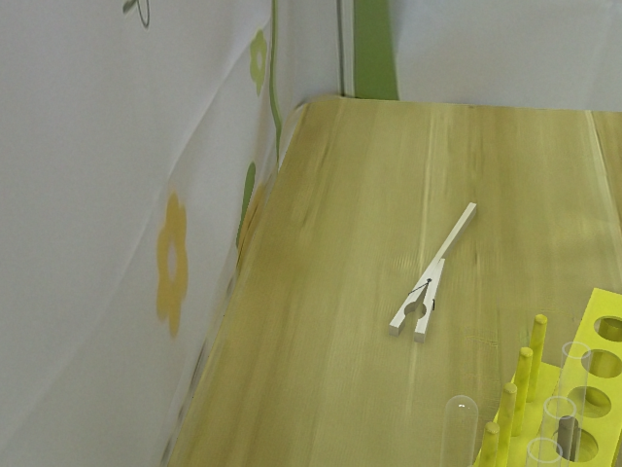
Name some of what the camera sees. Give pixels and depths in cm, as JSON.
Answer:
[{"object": "wooden test tube holder", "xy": [430, 277], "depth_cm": 65.8}, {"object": "empty glass test tube", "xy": [461, 420], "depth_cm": 34.7}]

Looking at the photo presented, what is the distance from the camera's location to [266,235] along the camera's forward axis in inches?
28.63

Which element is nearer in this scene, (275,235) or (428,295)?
(428,295)

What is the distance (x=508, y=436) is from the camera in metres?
0.483

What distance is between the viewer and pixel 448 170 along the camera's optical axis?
2.644 ft

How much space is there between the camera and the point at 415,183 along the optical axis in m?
0.789

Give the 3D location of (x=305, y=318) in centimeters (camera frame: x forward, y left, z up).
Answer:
(63.8, 0.4, -6.5)

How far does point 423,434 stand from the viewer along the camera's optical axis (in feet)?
1.783

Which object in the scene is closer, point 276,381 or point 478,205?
point 276,381

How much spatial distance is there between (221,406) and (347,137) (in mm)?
379

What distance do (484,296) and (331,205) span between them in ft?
0.579

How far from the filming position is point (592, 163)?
2.655ft

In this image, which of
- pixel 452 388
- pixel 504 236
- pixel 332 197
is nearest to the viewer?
pixel 452 388

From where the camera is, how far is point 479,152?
0.833 m

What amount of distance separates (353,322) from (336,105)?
0.357 metres

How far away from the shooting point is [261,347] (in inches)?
24.17

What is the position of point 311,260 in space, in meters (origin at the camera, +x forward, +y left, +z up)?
(0.697, 0.000, -0.022)

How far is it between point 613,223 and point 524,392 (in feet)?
0.934
